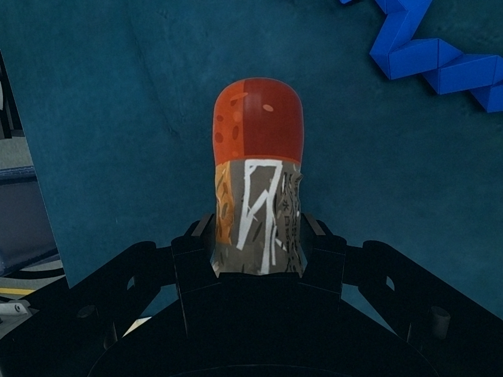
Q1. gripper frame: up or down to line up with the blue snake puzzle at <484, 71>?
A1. Up.

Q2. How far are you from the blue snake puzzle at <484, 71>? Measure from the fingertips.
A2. ~0.210 m.

